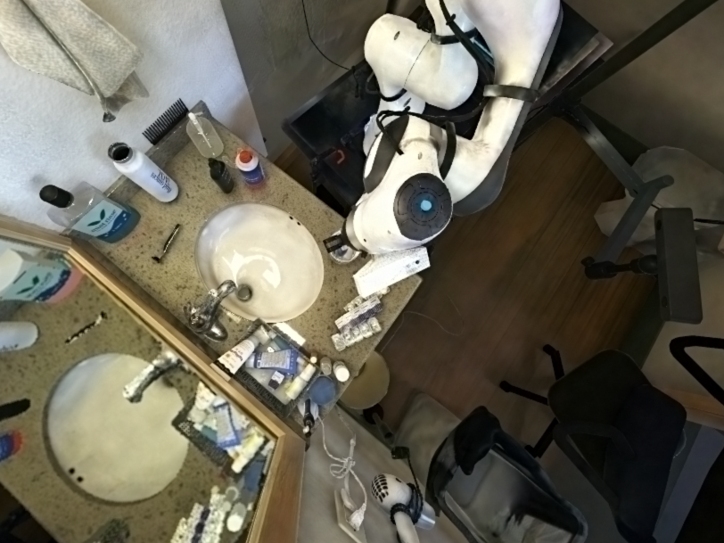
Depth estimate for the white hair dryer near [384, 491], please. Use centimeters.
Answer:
approx. 84.3 cm
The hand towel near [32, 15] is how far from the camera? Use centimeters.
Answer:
approx. 39.3 cm
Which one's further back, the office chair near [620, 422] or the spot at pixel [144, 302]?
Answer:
the office chair near [620, 422]
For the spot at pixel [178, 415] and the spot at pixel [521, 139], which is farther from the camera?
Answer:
the spot at pixel [521, 139]
